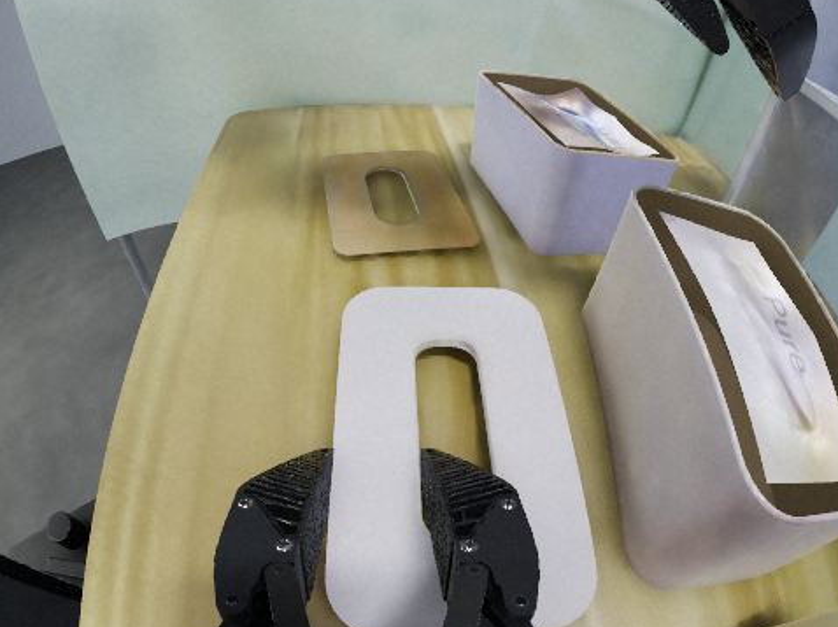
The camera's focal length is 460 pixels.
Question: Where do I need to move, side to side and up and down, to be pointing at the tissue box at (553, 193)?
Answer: 105 mm to the right and 115 mm up, roughly.

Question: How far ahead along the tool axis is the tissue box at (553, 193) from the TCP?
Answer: I'd say 100 mm.

